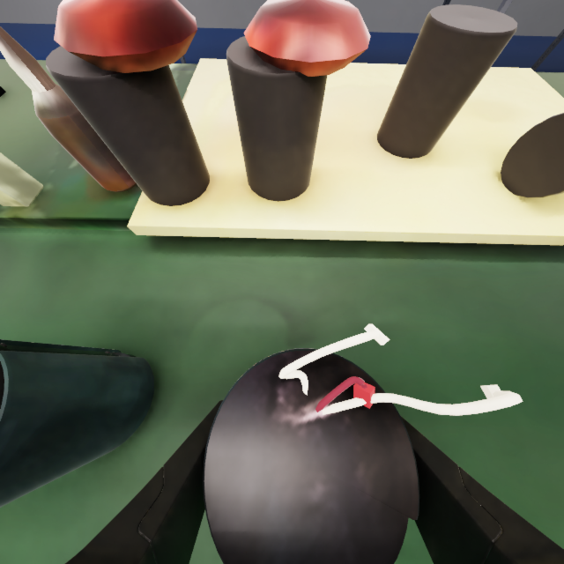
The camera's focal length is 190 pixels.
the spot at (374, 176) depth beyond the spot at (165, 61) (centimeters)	11
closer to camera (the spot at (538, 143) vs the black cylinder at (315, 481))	black cylinder at (315, 481)
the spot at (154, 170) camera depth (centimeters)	16
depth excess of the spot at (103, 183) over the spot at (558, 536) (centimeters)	9
